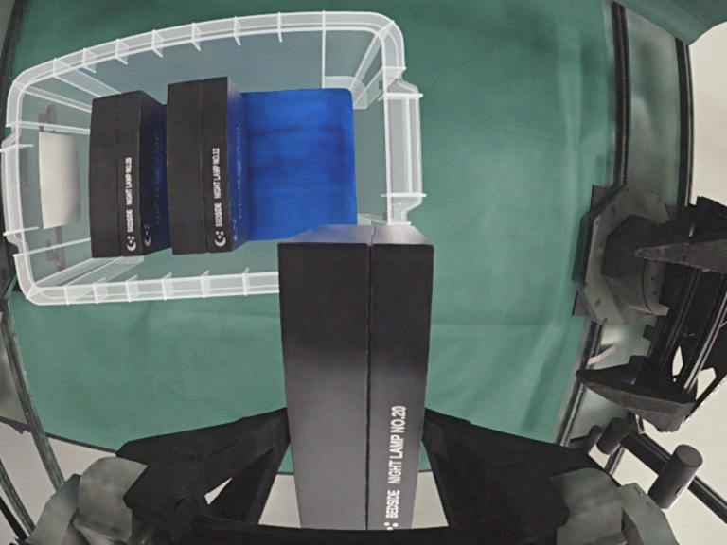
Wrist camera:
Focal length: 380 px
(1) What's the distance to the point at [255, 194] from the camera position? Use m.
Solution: 0.360m
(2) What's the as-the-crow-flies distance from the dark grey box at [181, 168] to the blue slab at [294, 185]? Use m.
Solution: 0.126m
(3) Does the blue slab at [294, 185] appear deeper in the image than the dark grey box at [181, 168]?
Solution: Yes
